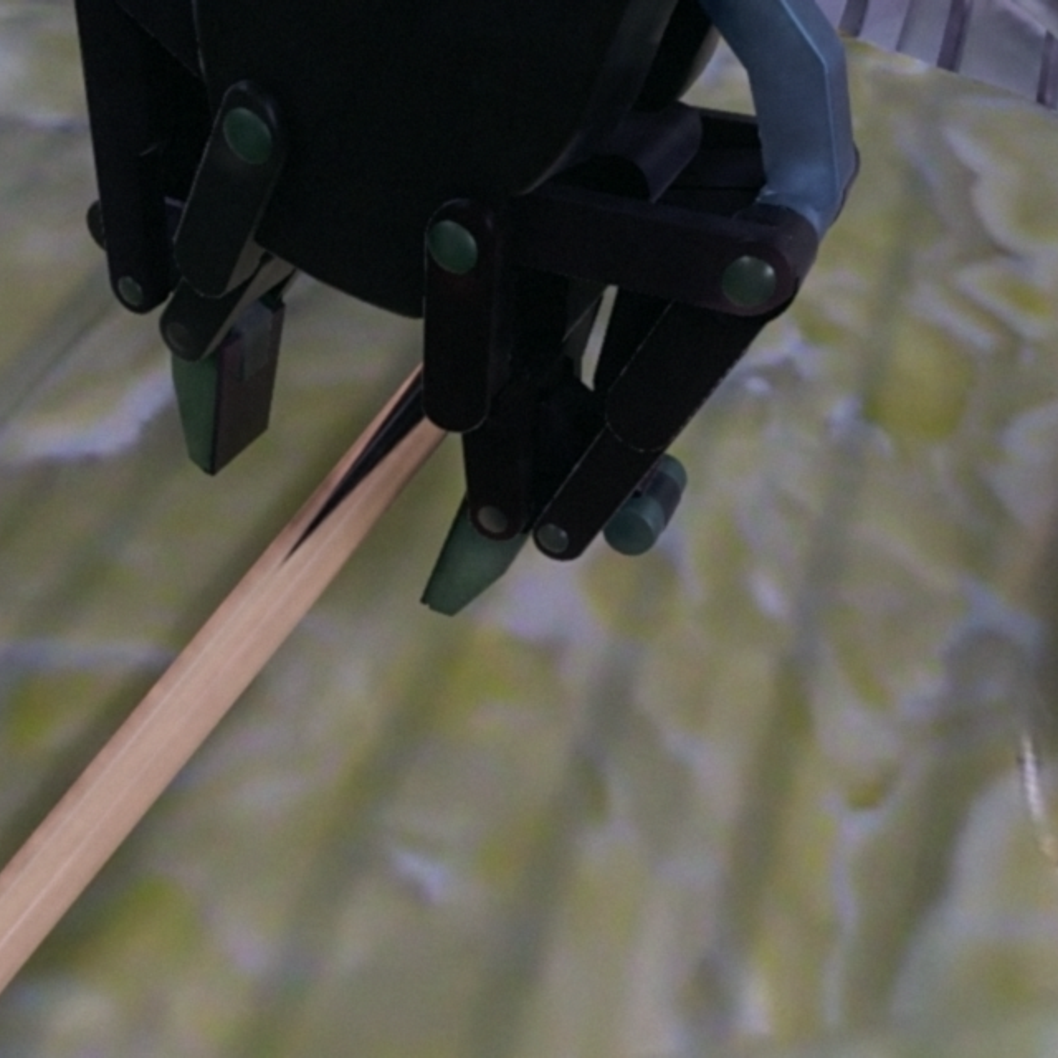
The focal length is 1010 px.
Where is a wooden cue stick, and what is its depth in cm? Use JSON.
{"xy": [242, 638], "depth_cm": 20.7}
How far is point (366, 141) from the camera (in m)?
0.129
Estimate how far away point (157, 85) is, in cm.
15.5
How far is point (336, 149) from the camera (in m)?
0.132
